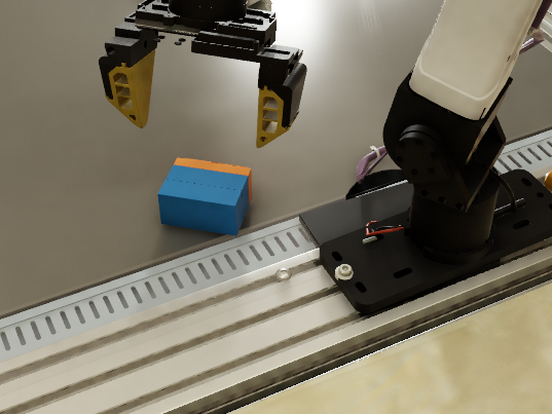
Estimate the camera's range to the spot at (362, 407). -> It's about 61.7 cm away.
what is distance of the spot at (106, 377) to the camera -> Looks like 64.6 cm.
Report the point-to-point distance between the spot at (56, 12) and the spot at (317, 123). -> They're about 33.2 cm apart.
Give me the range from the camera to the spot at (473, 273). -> I'd estimate 71.1 cm.
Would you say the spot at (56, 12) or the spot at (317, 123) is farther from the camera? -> The farther one is the spot at (56, 12).
